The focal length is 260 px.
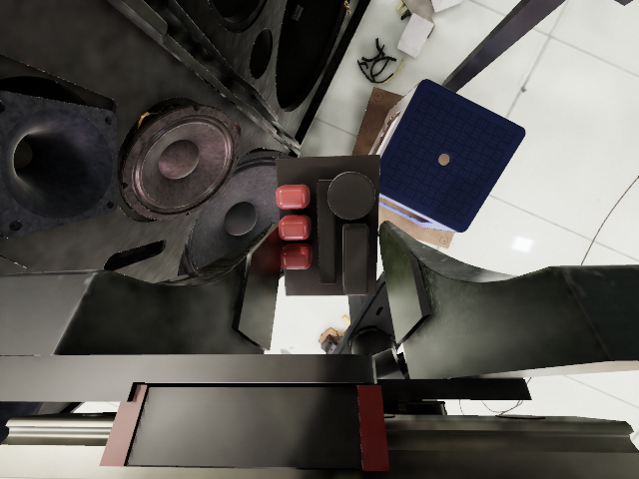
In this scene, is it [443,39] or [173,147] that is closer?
[173,147]

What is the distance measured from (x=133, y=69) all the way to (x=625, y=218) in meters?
1.370

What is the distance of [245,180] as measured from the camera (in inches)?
25.45

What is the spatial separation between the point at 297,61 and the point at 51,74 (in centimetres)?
80.5

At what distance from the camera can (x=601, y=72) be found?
2.634 feet

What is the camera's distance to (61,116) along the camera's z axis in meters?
0.185

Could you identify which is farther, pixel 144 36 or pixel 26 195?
pixel 144 36

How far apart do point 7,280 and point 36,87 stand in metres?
0.596

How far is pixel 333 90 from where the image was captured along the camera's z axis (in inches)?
34.04

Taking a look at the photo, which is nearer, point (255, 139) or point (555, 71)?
point (255, 139)

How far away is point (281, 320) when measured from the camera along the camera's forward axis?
1.034 meters

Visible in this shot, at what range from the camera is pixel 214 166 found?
384 mm

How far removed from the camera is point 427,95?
0.533 m

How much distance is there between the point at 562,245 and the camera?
90.7cm

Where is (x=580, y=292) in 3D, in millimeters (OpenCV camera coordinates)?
(33, 7, 33)

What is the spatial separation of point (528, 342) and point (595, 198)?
1234mm

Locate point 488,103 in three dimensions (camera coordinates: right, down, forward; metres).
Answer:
(0.552, -0.445, 0.840)
